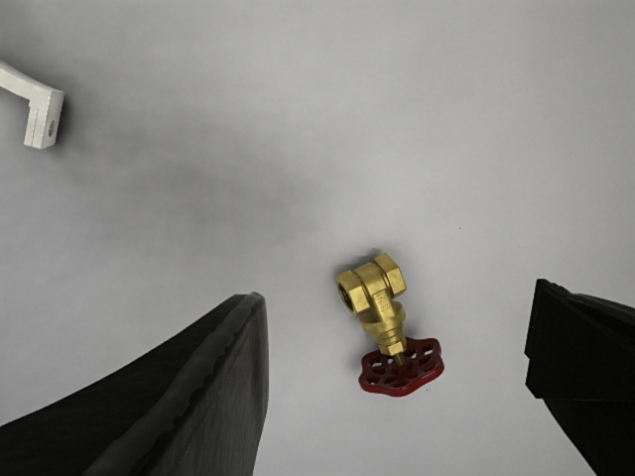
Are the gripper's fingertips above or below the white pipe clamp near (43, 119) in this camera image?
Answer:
In the camera image, the gripper's fingertips are below the white pipe clamp near (43, 119).
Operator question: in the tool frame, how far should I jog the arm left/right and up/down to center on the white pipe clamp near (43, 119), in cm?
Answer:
It's 11.6 cm to the left and 4.1 cm up in the gripper's frame.
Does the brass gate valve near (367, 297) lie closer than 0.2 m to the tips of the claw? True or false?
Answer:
true
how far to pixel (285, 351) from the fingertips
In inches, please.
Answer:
The gap is 6.4 in.
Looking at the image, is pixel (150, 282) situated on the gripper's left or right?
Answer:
Going by the photo, left.
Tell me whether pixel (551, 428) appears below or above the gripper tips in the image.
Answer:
Pixel (551, 428) appears below the gripper tips in the image.
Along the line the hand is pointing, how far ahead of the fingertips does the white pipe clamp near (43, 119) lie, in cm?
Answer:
Looks like 7.8 cm.
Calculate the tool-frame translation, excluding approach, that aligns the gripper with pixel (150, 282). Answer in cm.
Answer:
In the gripper's frame, pointing the fingers straight at pixel (150, 282) calls for a shift of 9.9 cm to the left and 3.4 cm down.
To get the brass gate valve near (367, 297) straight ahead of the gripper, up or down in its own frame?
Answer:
It's down.
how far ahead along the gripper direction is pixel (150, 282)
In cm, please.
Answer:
About 10.8 cm along the axis.
